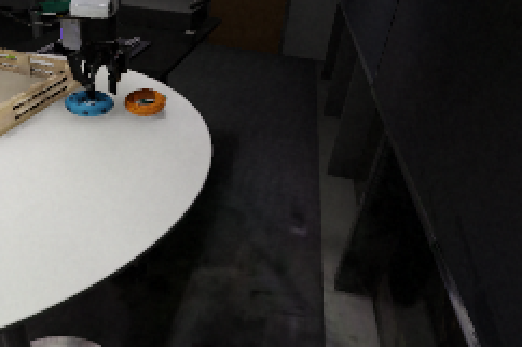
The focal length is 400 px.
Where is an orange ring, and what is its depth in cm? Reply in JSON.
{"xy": [152, 106], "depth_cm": 82.6}
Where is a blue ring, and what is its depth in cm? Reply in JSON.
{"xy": [74, 102], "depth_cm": 80.0}
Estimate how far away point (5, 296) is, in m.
0.430
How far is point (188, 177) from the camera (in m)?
0.658
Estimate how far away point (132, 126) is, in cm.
79.5
